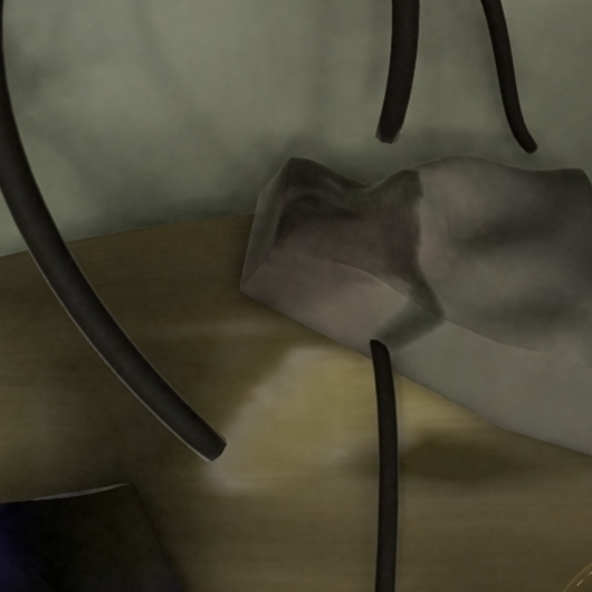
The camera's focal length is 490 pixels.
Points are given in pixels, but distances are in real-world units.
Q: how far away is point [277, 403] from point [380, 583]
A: approx. 0.07 metres
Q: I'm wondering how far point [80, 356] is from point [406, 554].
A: approx. 0.16 metres
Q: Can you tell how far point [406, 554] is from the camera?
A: approx. 0.13 metres
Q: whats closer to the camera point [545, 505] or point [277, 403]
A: point [545, 505]
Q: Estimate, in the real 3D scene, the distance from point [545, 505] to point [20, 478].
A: approx. 0.20 metres
